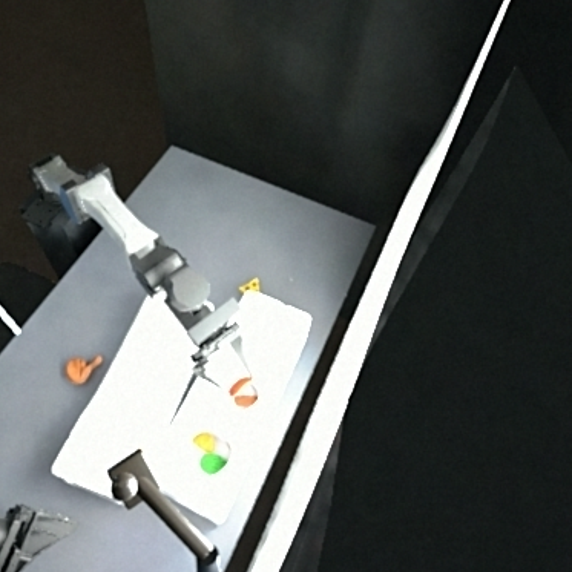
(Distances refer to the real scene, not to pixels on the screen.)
Prompt: how far away is the point at (x=198, y=488) from the point at (x=247, y=480)
Response: The distance of the point at (x=247, y=480) from the point at (x=198, y=488) is about 0.155 m.

Prompt: Depth check: which is nearer the camera, the point at (x=266, y=310) or the point at (x=74, y=169)?
Response: Looking at the point at (x=266, y=310) and the point at (x=74, y=169), the camera sits closer to the point at (x=266, y=310).

Prompt: Tell me the distance between the camera and the point at (x=198, y=488).
Response: The photo places the point at (x=198, y=488) at a depth of 0.828 m.

Prompt: What distance is the point at (x=190, y=290) from the camera at?
Response: The point at (x=190, y=290) sits 0.767 m from the camera.

Prompt: What is the direct line distance between the point at (x=266, y=310) and the point at (x=190, y=290)?
Response: The distance from the point at (x=266, y=310) to the point at (x=190, y=290) is 0.264 m.

Prompt: How far is it from the point at (x=74, y=169) over to the point at (x=223, y=328)?
Response: The estimated distance from the point at (x=223, y=328) to the point at (x=74, y=169) is 0.741 m.

